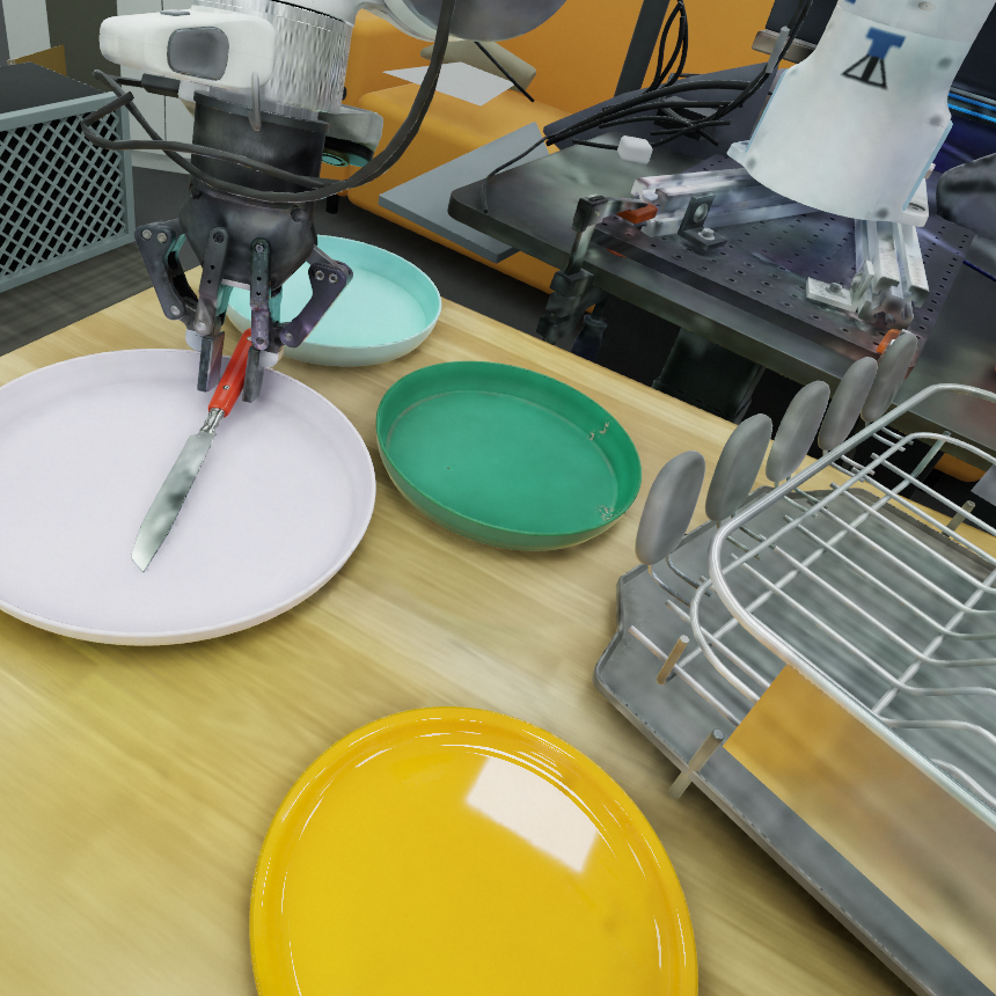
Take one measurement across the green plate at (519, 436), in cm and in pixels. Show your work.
Actual span ~ 18.3 cm
Edge pixels: (376, 413), (634, 499)
Span in pixels = sqrt((634 - 376)**2 + (499 - 413)**2) = 272 px
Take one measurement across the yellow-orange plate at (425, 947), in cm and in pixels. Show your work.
Actual span ~ 17.8 cm
Edge pixels: (252, 886), (680, 886)
Span in pixels = 680 - 252 = 428 px
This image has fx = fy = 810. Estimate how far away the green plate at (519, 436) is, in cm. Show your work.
Depth = focal length * actual span / span in pixels = 810 * 18.3 / 272 = 54.5 cm
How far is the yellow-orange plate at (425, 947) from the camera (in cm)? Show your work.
Depth = focal length * actual span / span in pixels = 810 * 17.8 / 428 = 33.7 cm
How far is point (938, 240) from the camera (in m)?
0.904
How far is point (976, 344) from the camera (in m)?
0.736
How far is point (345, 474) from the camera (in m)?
0.516
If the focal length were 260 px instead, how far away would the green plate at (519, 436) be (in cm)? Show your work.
Depth = focal length * actual span / span in pixels = 260 * 18.3 / 272 = 17.5 cm
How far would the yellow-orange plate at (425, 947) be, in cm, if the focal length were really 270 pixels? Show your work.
Depth = focal length * actual span / span in pixels = 270 * 17.8 / 428 = 11.2 cm
